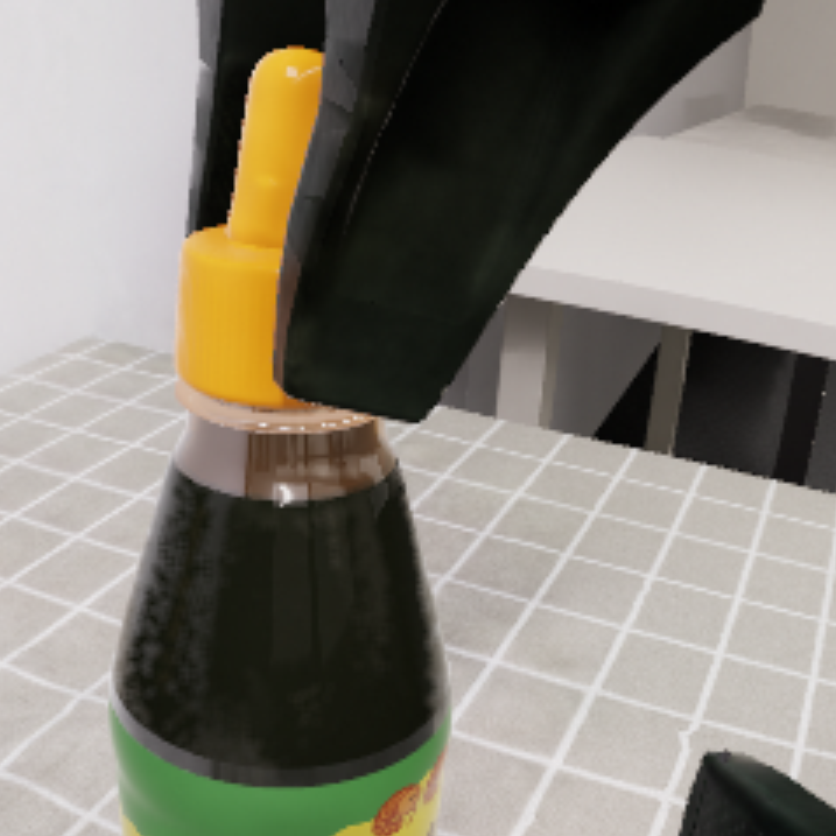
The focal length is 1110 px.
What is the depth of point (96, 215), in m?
0.721
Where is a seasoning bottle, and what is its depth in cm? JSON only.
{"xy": [306, 673], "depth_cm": 15.0}
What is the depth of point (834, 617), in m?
0.442
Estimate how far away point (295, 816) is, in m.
0.155
